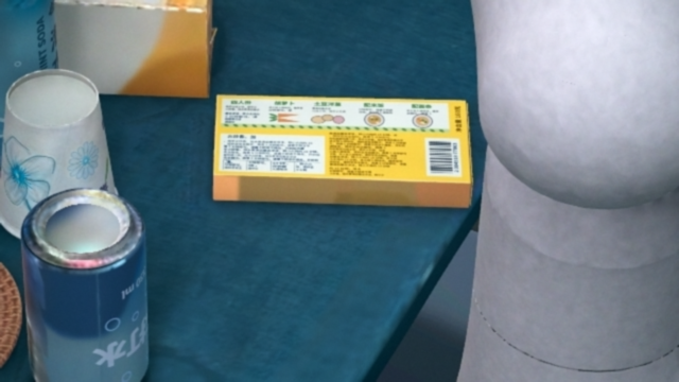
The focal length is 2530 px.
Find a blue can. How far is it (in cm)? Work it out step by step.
Position in the image: (86, 240)
Edge pixels: (24, 286), (146, 283)
Apparent span = √((146 - 24)² + (286 - 283)²) = 122 px
Actual span ≈ 6.4 cm
Depth = focal length × actual span / apparent span = 2530 × 6.4 / 122 = 132.7 cm
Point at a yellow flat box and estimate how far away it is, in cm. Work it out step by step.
Position in the image: (399, 136)
Edge pixels: (214, 148), (471, 154)
Apparent span = √((471 - 214)² + (154 - 148)²) = 257 px
Actual span ≈ 15.3 cm
Depth = focal length × actual span / apparent span = 2530 × 15.3 / 257 = 150.6 cm
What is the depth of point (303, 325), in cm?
142.6
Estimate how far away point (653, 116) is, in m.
0.995
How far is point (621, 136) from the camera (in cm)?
99.7
